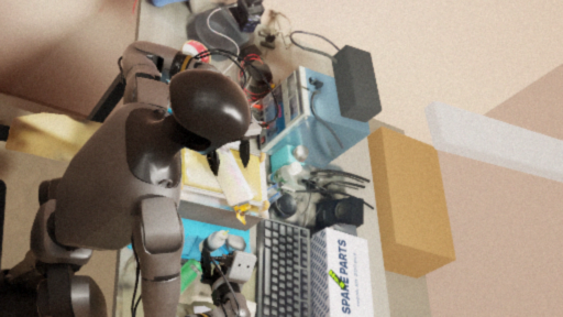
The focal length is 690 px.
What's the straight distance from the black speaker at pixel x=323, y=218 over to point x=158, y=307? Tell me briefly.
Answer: 2.3ft or so.
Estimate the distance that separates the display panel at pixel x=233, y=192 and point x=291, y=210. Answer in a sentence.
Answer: I get 0.8ft.
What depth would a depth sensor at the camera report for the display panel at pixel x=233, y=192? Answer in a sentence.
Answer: It's 5.0ft away.
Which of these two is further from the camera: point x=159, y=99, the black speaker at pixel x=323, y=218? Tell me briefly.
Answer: The black speaker at pixel x=323, y=218.
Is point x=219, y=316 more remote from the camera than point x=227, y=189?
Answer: no
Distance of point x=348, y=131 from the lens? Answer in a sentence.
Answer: It's roughly 5.7ft from the lens.
